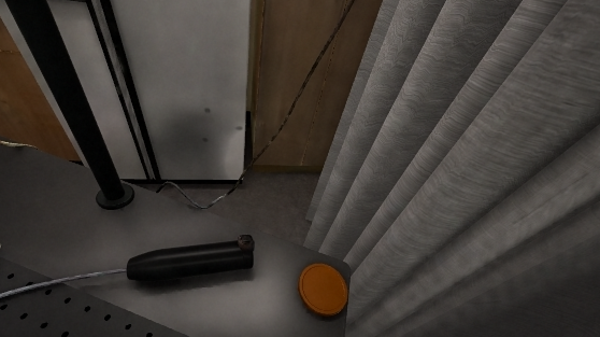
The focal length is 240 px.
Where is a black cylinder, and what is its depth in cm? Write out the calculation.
Location: (194, 263)
Edges: (188, 245), (192, 276)
Size in pixels = √((192 − 188)² + (276 − 245)²) = 31 px
True size ≈ 3.8 cm
Depth = focal length × true size / size in pixels = 240 × 3.8 / 31 = 29.4 cm
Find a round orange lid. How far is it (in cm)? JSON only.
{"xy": [318, 283], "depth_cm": 32.3}
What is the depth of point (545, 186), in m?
0.281
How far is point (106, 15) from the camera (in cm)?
82.7
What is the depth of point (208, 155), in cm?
133.1
